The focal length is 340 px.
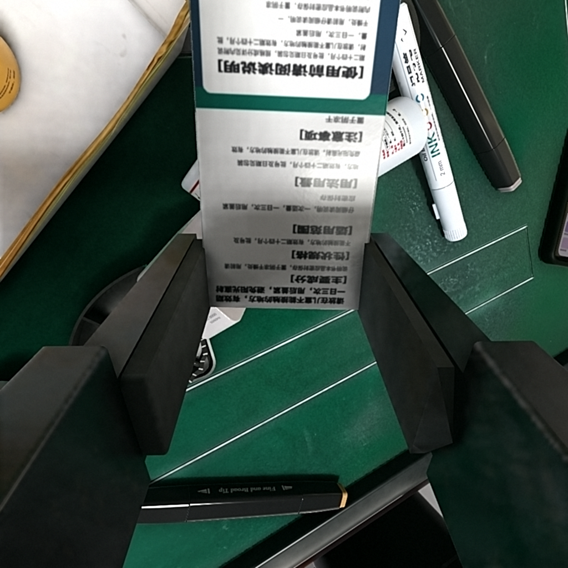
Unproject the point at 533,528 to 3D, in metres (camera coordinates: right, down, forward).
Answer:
(0.021, 0.020, 0.028)

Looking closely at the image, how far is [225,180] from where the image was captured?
64 mm

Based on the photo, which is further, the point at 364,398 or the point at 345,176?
the point at 364,398

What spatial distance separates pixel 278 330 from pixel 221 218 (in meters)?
0.16

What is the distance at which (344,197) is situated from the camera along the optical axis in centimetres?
6.6

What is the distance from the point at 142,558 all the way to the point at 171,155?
247 millimetres

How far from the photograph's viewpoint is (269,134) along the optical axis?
0.06 meters

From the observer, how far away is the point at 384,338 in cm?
5.7

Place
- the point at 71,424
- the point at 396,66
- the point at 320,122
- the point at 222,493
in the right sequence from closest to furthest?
the point at 71,424 → the point at 320,122 → the point at 396,66 → the point at 222,493

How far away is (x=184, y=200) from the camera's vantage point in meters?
0.19

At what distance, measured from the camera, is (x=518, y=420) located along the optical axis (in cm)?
3.0

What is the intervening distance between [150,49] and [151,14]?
0.01m

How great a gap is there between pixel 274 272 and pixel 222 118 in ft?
0.10

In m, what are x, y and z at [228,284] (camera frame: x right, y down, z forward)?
(-0.012, 0.000, 0.072)

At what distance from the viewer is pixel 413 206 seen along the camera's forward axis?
0.24m

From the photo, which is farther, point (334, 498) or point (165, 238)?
point (334, 498)

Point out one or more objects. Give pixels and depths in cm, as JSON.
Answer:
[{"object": "long black pen", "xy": [287, 494], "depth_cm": 22.4}, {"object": "white medicine carton", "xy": [295, 190], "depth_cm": 6.5}, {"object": "black marker", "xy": [458, 82], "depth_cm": 21.4}]

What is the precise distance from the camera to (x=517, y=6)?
23.7 cm
